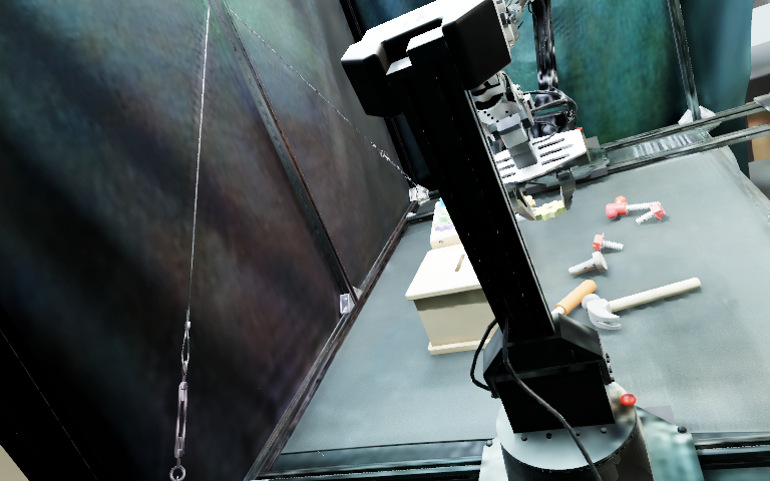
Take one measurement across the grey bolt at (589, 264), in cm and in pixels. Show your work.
Actual size ≈ 5.8 cm
Edges: (569, 271), (604, 260)
Apparent size = √((604 − 569)² + (271 − 260)²) = 37 px
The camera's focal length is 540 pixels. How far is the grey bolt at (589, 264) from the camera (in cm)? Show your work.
Distance from the camera = focal length × actual size / apparent size = 540 × 5.8 / 37 = 84.6 cm
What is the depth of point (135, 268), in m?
0.644
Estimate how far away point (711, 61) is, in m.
1.288
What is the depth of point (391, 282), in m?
1.163
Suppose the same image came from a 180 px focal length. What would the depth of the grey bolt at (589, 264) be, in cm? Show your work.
Distance from the camera = focal length × actual size / apparent size = 180 × 5.8 / 37 = 28.2 cm
